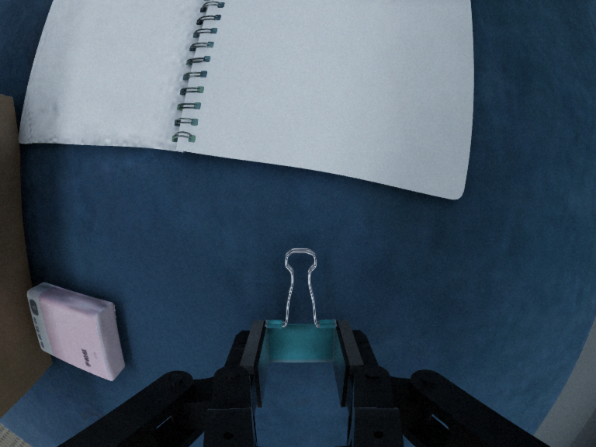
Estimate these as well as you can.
What is the pink tissue pack's position relative to the fingertips, in the tool frame?
A: left by 13.4 centimeters / down by 1.2 centimeters / forward by 0.9 centimeters
B: right by 13.4 centimeters / down by 1.2 centimeters / forward by 0.9 centimeters

A

